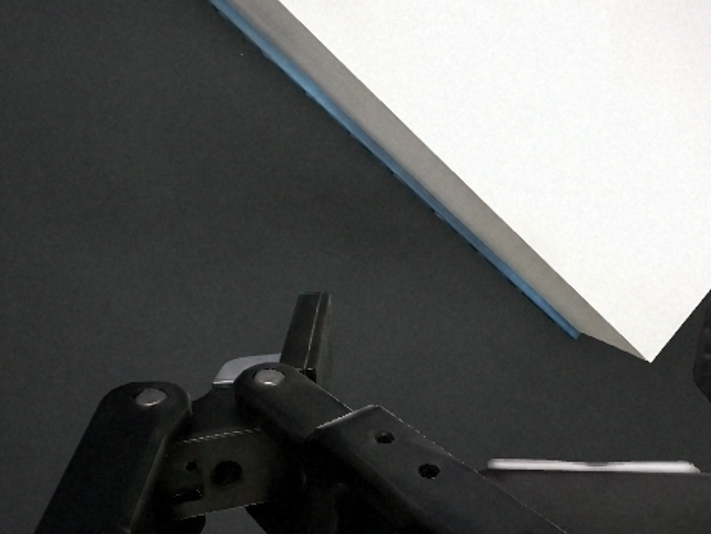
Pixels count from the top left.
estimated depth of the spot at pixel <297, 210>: 236 mm
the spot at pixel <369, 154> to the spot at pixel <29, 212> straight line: 108 mm
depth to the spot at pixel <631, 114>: 218 mm
